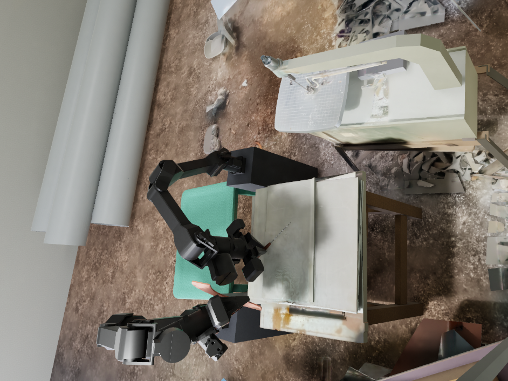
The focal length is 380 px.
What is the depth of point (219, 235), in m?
1.56
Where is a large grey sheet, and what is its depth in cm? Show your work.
Location: (338, 231)
Endpoints: (315, 305), (317, 181)
Apparent span = √((317 - 315)² + (305 - 181)²) = 124 px
Actual span ≈ 34.8 cm
Distance = focal length · actual span / apparent span = 380 · 34.8 / 124 = 106.6 cm
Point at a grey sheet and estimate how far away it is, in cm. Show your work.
Location: (296, 267)
Endpoints: (288, 299), (290, 182)
Apparent span = √((290 - 288)² + (299 - 182)²) = 117 px
Actual span ≈ 34.9 cm
Distance = focal length · actual span / apparent span = 380 · 34.9 / 117 = 113.4 cm
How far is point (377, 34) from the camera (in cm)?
167.5
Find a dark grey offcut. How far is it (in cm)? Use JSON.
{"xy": [498, 276], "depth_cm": 119.5}
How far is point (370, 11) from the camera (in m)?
1.73
